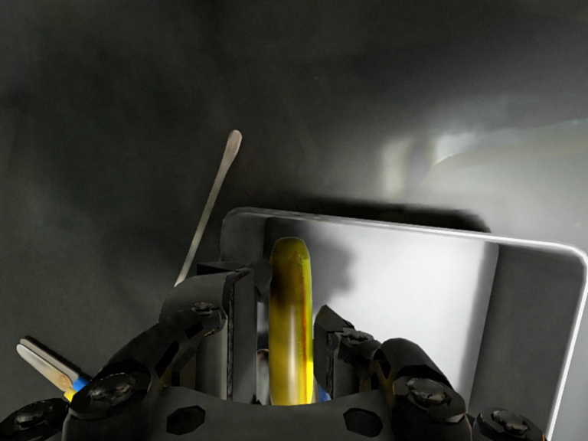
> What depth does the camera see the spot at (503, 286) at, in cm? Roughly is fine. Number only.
11
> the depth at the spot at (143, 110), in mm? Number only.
153
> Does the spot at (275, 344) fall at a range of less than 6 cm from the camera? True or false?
false
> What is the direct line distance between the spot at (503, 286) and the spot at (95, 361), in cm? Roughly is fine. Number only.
26
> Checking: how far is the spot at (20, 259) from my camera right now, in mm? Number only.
187
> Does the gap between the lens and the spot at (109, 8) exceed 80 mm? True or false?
true
